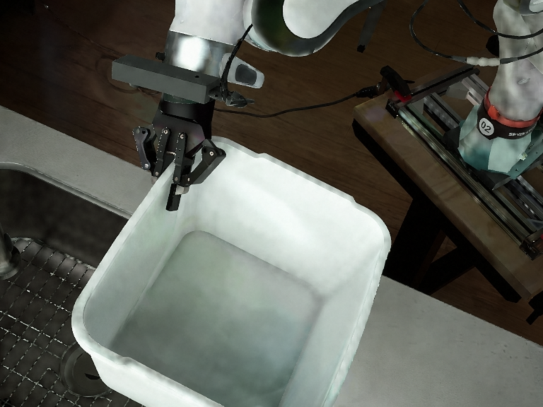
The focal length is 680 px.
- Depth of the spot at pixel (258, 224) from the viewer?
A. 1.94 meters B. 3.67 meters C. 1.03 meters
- C.
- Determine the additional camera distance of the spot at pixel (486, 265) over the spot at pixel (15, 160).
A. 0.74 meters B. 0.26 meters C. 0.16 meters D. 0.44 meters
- B.
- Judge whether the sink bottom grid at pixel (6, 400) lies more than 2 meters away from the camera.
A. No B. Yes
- A.
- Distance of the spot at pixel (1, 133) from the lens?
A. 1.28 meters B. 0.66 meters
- A.
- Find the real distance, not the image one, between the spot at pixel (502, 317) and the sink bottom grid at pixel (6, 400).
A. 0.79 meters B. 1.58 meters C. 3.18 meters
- B.
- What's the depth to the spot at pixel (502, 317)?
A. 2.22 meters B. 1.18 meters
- A.
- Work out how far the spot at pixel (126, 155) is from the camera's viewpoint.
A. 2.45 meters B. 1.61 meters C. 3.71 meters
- A.
